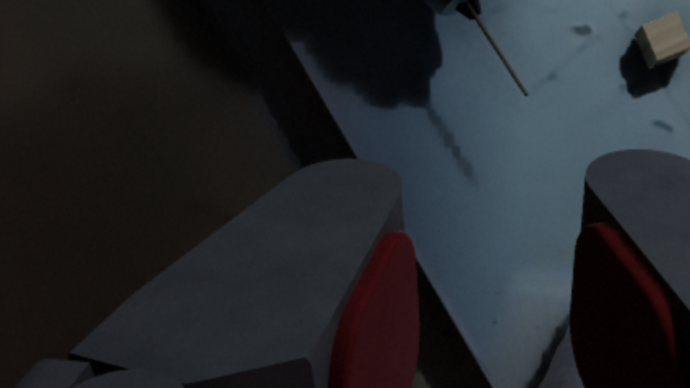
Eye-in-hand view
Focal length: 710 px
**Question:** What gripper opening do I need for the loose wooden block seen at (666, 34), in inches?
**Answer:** 0.5 inches

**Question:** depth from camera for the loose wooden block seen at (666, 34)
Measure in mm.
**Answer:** 183 millimeters

